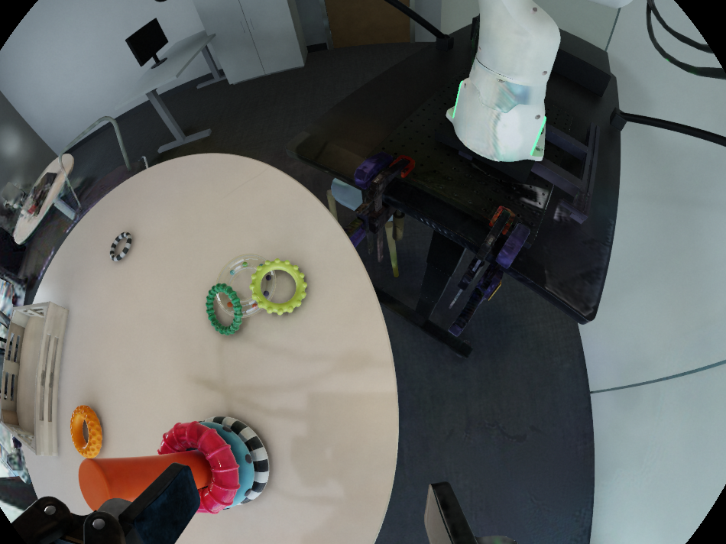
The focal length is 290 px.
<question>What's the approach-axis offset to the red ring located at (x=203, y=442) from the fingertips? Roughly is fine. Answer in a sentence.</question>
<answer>In the gripper's forward direction, the gap from the tips to the red ring located at (x=203, y=442) measures 11 centimeters.</answer>
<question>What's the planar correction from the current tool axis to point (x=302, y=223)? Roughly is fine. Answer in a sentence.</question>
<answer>To line the gripper up with point (x=302, y=223) in its own frame, it should move 5 centimeters to the left and 15 centimeters up.</answer>
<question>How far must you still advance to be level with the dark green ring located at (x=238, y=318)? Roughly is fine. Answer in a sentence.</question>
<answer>In the pointing direction, the distance still to close between the jaws and the dark green ring located at (x=238, y=318) is 22 centimeters.</answer>
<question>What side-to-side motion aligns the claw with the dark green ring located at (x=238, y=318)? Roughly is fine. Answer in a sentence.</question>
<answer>The lateral offset of the dark green ring located at (x=238, y=318) from the gripper fingertips is 12 centimeters to the left.</answer>
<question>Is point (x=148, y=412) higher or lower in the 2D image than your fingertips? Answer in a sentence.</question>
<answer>In the 2D image, point (x=148, y=412) appears higher than the fingertips.</answer>
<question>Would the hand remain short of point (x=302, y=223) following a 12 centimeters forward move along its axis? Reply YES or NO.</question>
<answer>YES.</answer>
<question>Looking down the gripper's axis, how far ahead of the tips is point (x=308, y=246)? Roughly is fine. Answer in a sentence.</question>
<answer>Depth-wise, along the approach, point (x=308, y=246) lies in front of the fingers by 28 centimeters.</answer>
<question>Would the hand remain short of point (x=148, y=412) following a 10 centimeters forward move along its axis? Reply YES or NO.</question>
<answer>YES.</answer>
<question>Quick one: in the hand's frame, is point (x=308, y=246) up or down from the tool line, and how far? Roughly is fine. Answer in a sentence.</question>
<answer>The TCP, moving up or down in the gripper's own frame to center on point (x=308, y=246), needs to go 12 centimeters up.</answer>
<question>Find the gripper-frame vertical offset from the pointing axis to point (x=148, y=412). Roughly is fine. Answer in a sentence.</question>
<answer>For the arm to point straight at point (x=148, y=412), its up/down shift in gripper coordinates is 11 centimeters down.</answer>
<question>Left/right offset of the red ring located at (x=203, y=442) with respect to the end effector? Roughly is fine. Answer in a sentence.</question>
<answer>Lining my fingers up with the red ring located at (x=203, y=442) takes a sideways move of 12 centimeters to the left.</answer>
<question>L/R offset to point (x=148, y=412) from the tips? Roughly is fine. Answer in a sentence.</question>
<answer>Measured left/right from the fingertips, point (x=148, y=412) sits 26 centimeters to the left.</answer>
